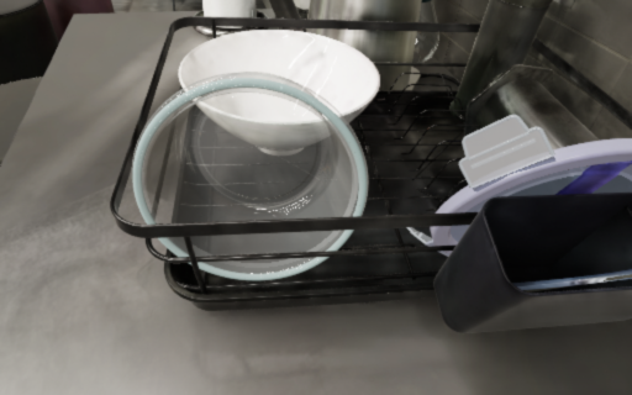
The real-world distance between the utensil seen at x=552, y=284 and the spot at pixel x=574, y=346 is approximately 13 centimeters.
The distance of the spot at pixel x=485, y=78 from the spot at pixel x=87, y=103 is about 49 centimeters.
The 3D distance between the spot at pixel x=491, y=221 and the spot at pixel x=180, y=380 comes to 23 centimeters.
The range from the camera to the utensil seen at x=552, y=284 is 24 centimeters.
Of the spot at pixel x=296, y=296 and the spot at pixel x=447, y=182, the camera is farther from the spot at pixel x=447, y=182.
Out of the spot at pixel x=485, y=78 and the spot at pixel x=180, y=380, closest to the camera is the spot at pixel x=180, y=380.
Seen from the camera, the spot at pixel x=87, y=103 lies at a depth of 54 centimeters.
